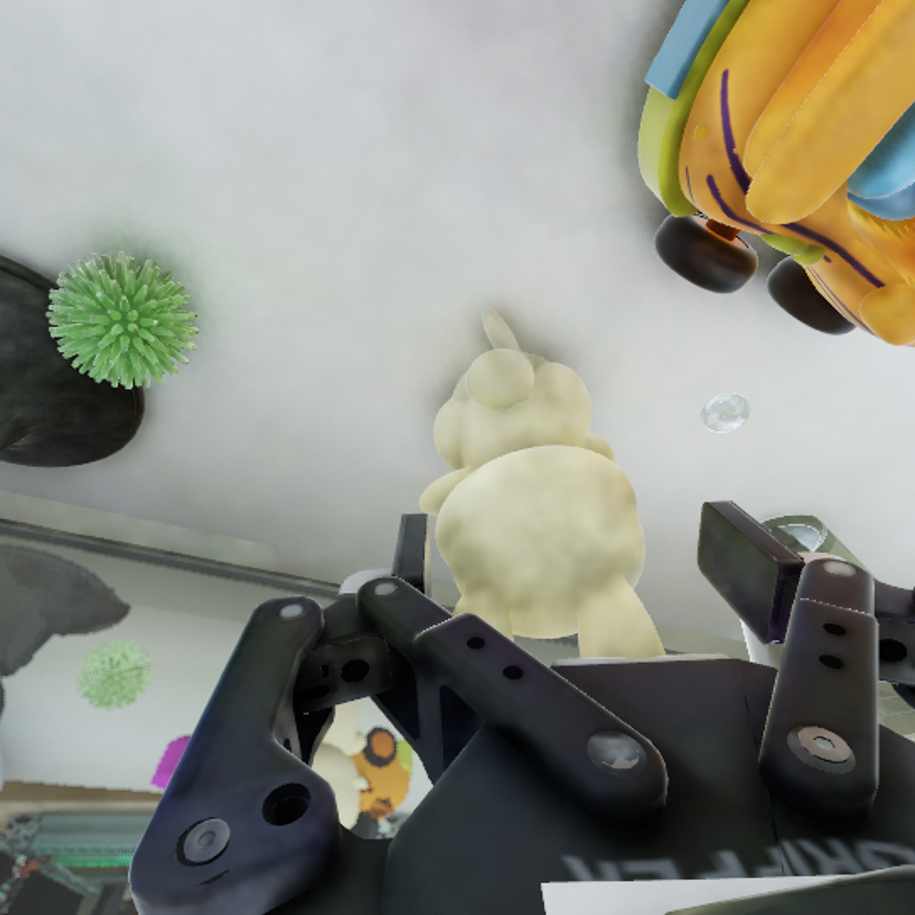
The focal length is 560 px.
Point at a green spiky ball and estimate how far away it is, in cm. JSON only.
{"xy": [118, 315], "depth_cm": 15.6}
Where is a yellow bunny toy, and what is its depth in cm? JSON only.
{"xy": [575, 540], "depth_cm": 14.2}
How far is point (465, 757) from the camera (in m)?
0.079
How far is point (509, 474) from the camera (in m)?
0.155
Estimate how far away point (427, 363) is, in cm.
20.8
